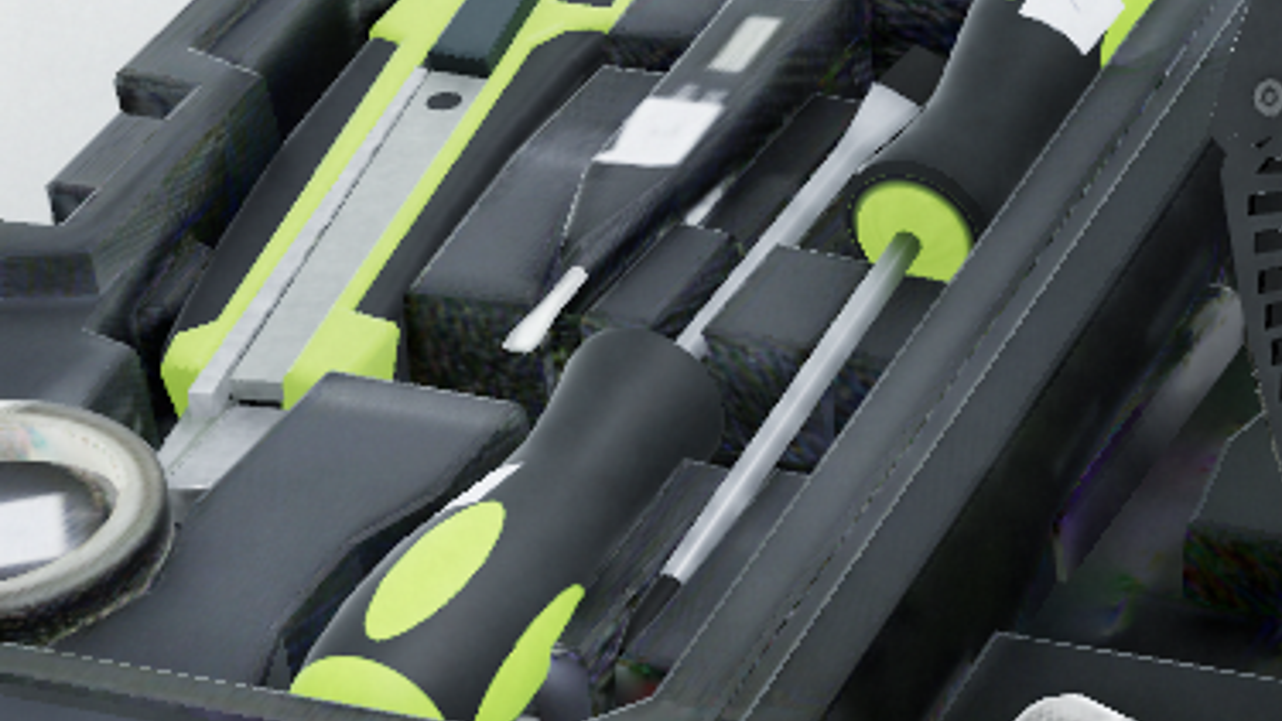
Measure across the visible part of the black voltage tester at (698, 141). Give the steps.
True span: about 1.8 cm
Endpoints: (646, 97), (738, 175)
Span in pixels = sqrt((738 - 646)^2 + (175 - 97)^2) = 121 px
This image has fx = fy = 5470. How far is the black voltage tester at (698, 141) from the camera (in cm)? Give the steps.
Depth = focal length * true span / span in pixels = 5470 * 1.8 / 121 = 81.4 cm
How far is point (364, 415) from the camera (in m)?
0.755
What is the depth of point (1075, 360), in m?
0.751
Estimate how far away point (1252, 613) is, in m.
0.745
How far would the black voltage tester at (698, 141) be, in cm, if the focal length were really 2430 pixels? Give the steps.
Depth = focal length * true span / span in pixels = 2430 * 1.8 / 121 = 36.1 cm
